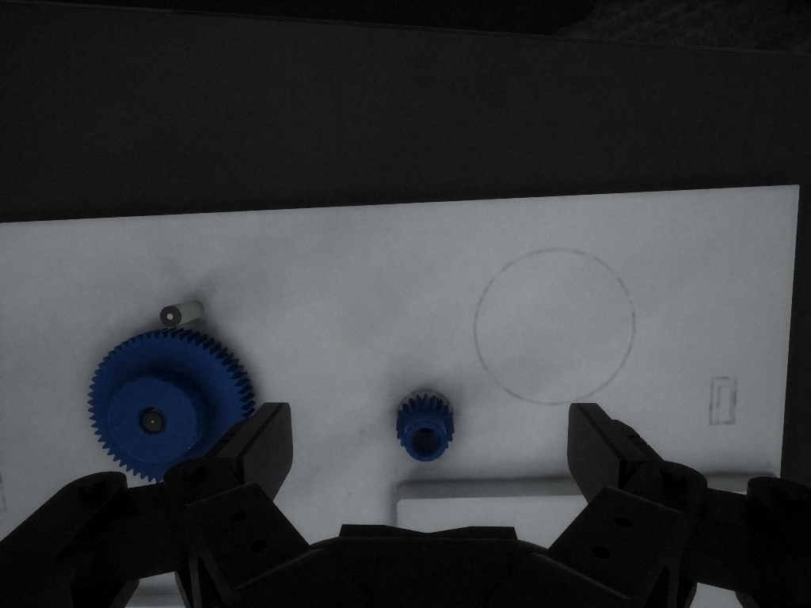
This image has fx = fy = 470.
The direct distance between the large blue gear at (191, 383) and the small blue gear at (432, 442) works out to 9 centimetres.
